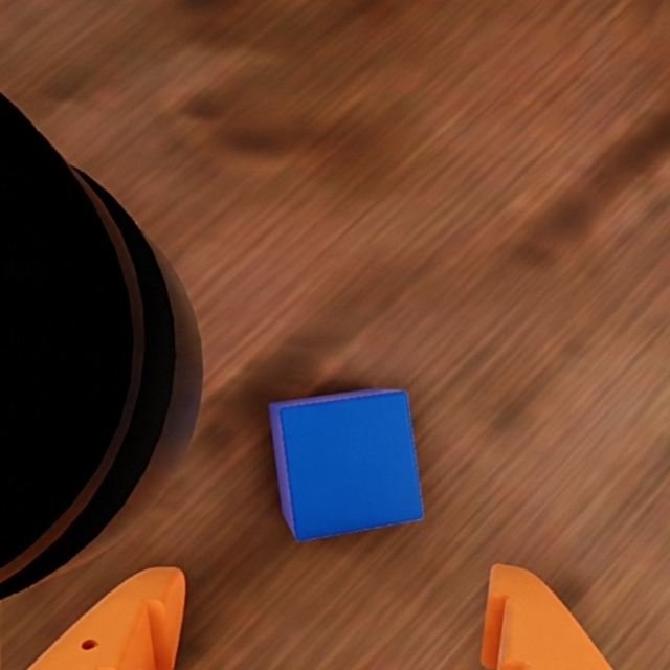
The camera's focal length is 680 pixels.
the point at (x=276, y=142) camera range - 12.0 cm
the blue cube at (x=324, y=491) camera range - 9.8 cm
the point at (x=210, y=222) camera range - 11.7 cm
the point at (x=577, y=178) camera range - 13.0 cm
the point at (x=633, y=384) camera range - 12.9 cm
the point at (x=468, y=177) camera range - 12.6 cm
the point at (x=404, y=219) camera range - 12.3 cm
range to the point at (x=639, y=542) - 12.7 cm
